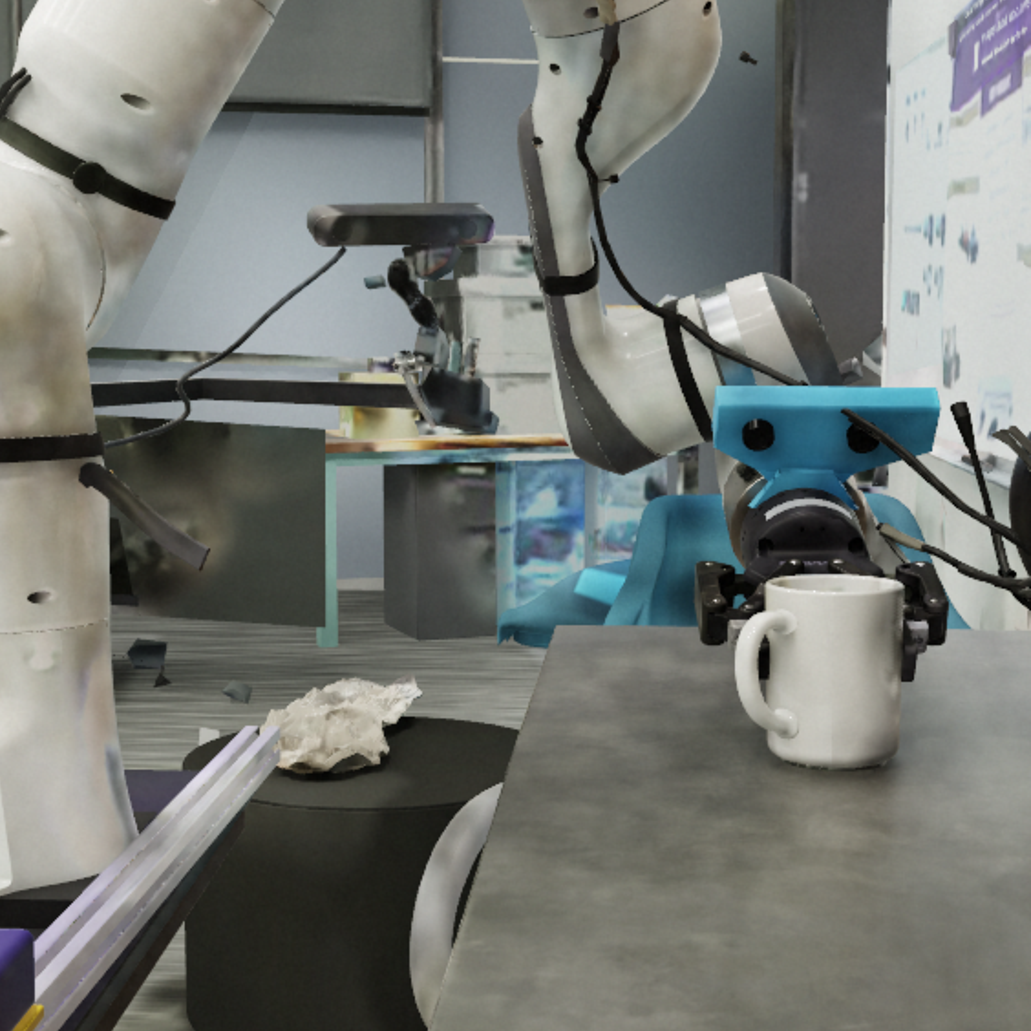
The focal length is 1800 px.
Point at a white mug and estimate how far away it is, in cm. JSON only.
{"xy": [849, 726], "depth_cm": 97.0}
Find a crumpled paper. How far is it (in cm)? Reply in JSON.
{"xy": [318, 737], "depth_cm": 287.6}
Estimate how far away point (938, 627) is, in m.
1.029
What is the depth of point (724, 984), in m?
0.665
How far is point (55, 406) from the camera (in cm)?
93.8
